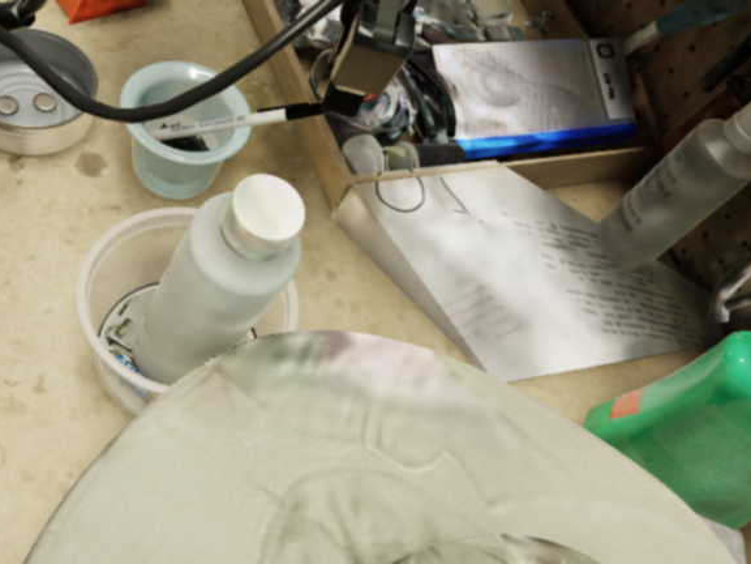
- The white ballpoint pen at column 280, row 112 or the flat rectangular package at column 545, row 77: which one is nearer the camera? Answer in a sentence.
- Between the flat rectangular package at column 545, row 77 and the white ballpoint pen at column 280, row 112, the nearer to the camera turns out to be the white ballpoint pen.
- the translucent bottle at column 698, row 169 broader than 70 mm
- no
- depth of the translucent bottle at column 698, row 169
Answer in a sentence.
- The photo places the translucent bottle at column 698, row 169 at a depth of 519 mm.
